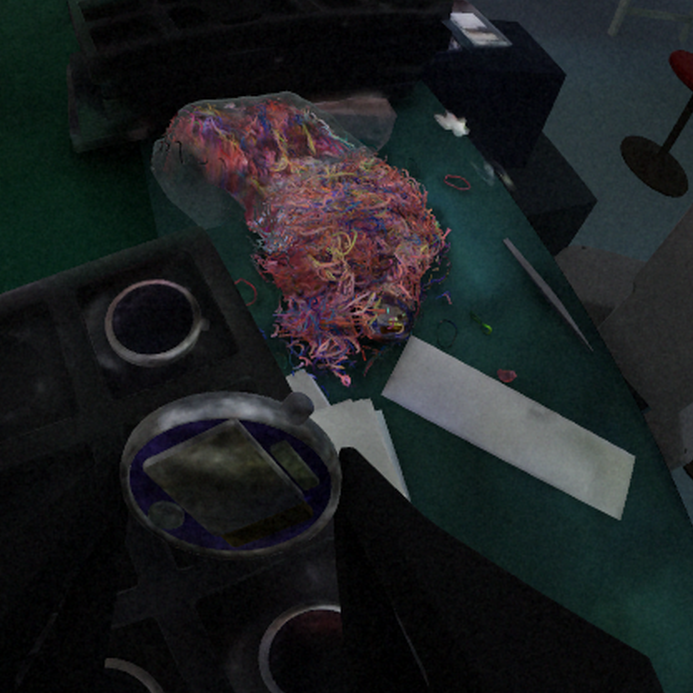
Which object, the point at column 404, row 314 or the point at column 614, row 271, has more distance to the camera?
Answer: point at column 614, row 271
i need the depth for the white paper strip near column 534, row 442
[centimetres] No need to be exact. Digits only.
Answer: 41
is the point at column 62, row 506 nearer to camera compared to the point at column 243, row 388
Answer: yes
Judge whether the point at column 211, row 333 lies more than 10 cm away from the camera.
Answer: yes
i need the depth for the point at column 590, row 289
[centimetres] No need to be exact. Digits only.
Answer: 95
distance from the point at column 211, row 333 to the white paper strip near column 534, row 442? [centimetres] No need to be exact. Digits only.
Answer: 28
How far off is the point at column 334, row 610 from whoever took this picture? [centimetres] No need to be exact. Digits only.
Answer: 19
